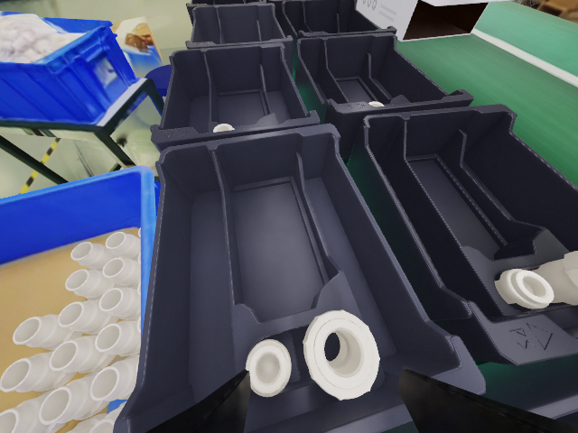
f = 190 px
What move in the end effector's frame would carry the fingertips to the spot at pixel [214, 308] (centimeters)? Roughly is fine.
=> Move the gripper 9 centimeters to the left, 5 centimeters down and 10 centimeters forward.
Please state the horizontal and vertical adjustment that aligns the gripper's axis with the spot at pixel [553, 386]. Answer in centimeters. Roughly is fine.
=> In the end effector's frame, pointing the fingers straight at the spot at pixel [553, 386] calls for a shift of 15 centimeters to the right and 4 centimeters down.
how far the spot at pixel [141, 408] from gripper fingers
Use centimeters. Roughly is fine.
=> 11 centimeters, roughly.
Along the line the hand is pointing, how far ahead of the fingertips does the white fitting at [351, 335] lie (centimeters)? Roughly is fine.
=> 3 centimeters.
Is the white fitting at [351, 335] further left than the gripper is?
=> no
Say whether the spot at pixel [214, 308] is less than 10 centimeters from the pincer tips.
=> no
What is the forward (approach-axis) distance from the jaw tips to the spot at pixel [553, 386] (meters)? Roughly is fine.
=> I'd say 0.02 meters.
